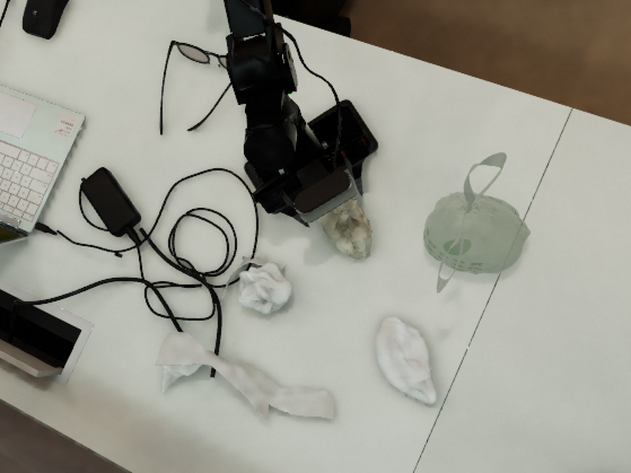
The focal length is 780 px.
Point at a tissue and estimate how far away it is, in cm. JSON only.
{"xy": [409, 366], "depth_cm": 102.3}
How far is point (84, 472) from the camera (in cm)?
101.1
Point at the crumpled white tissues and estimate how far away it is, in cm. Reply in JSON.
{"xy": [178, 350], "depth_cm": 107.9}
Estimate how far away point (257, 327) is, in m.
1.122
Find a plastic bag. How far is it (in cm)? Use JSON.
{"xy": [478, 222], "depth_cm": 93.4}
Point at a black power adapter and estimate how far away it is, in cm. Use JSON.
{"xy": [98, 195], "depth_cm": 120.1}
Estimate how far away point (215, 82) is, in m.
1.214
